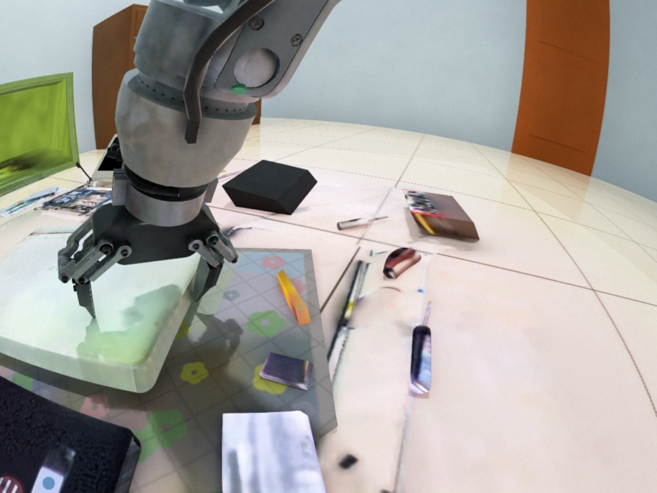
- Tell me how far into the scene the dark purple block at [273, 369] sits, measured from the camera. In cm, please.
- 22.7cm.
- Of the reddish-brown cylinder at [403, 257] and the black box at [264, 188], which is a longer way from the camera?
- The black box.
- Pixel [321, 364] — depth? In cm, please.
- 24.1cm.
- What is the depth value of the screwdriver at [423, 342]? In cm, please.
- 25.0cm.
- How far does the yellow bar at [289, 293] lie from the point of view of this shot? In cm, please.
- 30.9cm.
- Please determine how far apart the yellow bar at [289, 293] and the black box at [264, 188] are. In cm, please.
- 31.0cm.
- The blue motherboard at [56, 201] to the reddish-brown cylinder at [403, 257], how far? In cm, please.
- 78.3cm.
